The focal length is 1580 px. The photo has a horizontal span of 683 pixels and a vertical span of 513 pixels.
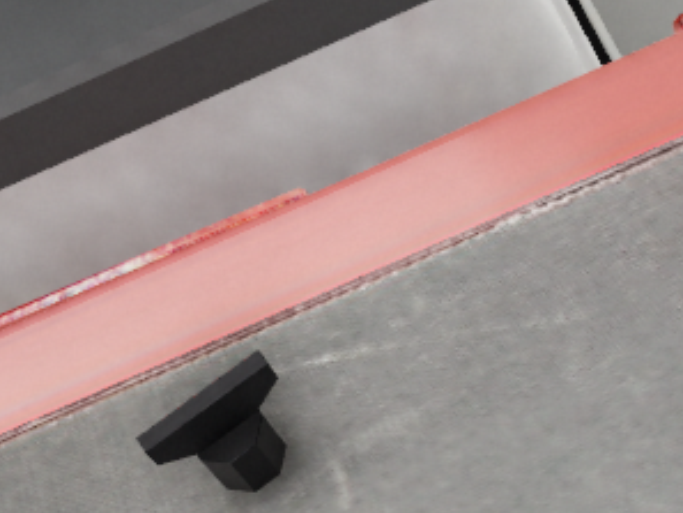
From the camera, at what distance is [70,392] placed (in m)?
0.462

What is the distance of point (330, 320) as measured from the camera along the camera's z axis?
450 mm

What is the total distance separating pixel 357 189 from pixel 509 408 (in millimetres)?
85

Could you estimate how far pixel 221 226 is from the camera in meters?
0.477

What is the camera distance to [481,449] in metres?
0.419

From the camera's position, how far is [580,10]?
1.145 metres

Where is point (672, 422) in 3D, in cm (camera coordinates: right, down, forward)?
(8.6, 4.3, 40.9)

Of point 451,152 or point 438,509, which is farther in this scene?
point 451,152

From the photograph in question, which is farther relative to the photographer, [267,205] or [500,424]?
[267,205]

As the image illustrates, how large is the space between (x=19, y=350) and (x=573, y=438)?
0.551 ft

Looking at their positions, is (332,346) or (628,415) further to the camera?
(332,346)

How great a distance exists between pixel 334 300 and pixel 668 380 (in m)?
0.098

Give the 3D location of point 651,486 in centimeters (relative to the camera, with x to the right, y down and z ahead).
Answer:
(8.0, 5.9, 40.3)

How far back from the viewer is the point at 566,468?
1.348ft

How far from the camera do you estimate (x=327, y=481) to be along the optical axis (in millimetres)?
426

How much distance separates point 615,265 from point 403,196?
67mm

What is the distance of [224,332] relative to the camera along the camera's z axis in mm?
458

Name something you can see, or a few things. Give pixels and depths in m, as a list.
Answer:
- black knob (256,458): 0.417 m
